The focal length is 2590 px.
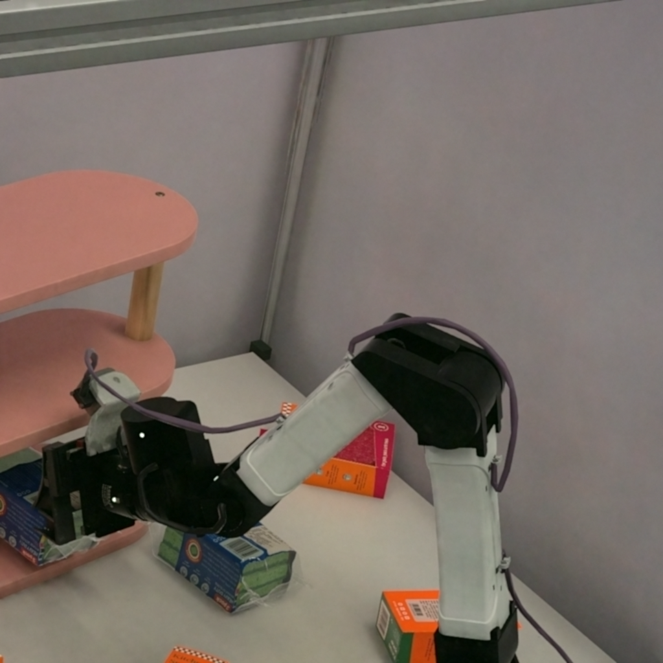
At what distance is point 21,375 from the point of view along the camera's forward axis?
2.611 m

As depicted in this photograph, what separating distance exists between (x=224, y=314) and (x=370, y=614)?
1.796ft

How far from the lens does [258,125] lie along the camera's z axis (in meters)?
2.992

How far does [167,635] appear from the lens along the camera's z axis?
2.594 metres

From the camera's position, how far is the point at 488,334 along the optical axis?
2.821 m

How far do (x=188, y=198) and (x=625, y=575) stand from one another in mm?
682

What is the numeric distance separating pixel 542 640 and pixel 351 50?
714 mm

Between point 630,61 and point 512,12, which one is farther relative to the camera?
point 630,61

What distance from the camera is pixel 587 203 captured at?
8.734ft

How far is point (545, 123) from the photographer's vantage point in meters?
2.696

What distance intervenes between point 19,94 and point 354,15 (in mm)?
1287

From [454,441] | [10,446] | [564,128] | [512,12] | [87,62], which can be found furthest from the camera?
[564,128]

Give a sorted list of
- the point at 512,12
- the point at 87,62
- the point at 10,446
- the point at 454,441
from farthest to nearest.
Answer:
the point at 10,446
the point at 454,441
the point at 512,12
the point at 87,62

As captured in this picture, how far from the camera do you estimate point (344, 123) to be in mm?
2977

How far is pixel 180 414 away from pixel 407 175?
0.589 m

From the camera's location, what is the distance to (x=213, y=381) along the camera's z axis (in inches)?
119.85

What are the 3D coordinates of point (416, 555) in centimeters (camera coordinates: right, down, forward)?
(9.2, 24.2, 279.8)

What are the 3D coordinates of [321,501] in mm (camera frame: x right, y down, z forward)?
(-11, 188, 2858)

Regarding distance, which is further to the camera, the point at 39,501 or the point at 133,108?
the point at 133,108

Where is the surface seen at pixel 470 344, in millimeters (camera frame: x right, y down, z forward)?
(126, 12, 2345)

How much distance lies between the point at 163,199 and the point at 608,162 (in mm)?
454

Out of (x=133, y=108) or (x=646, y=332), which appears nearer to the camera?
(x=646, y=332)

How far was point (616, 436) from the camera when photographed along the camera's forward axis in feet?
8.783
